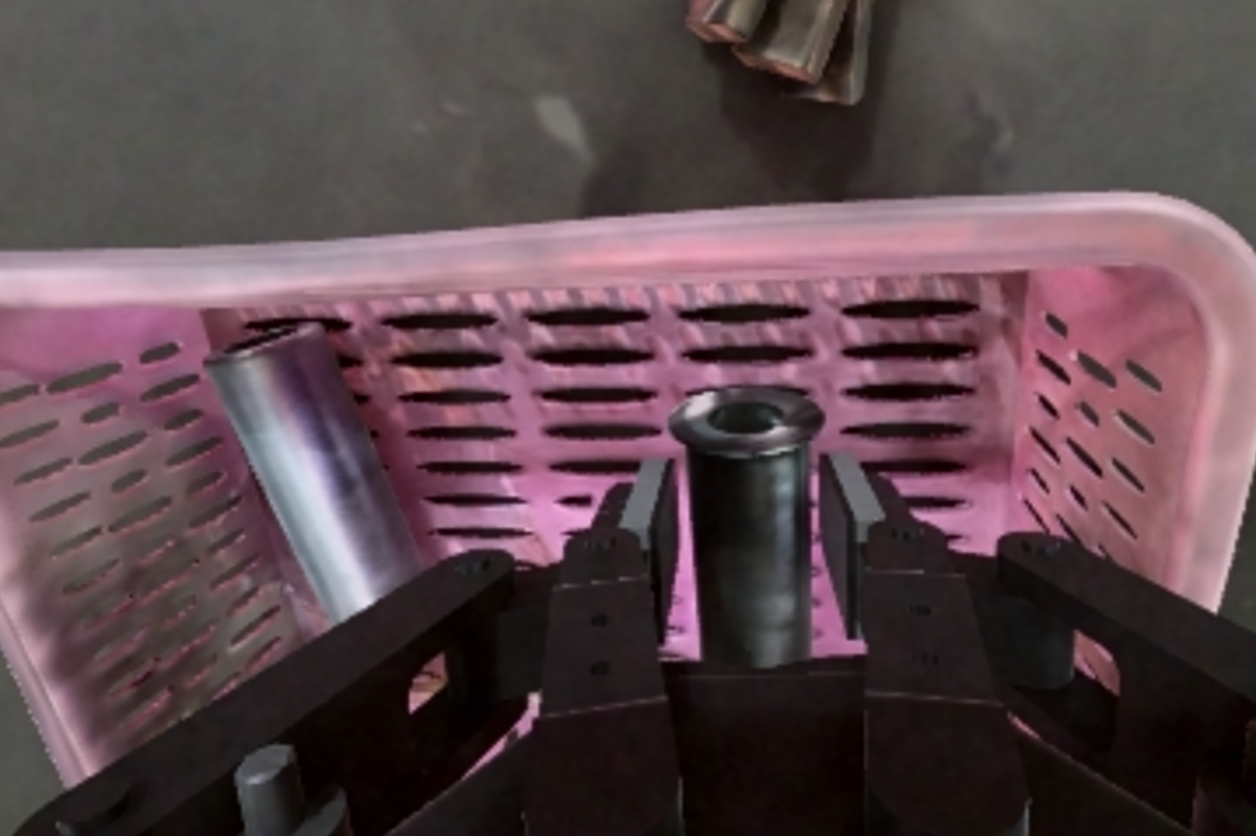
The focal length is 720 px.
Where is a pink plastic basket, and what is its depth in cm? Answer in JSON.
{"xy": [92, 313], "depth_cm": 18.9}
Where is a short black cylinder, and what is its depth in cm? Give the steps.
Pixel: (771, 543)
Opposite edges: (689, 528), (811, 528)
Size in the image = 811 - 689 = 122 px
Actual size ~ 2.5 cm
Distance from the camera = focal length * actual size / size in the image = 720 * 2.5 / 122 = 14.8 cm
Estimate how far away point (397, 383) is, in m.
0.218
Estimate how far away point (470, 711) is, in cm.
10.5
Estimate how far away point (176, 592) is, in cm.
21.4
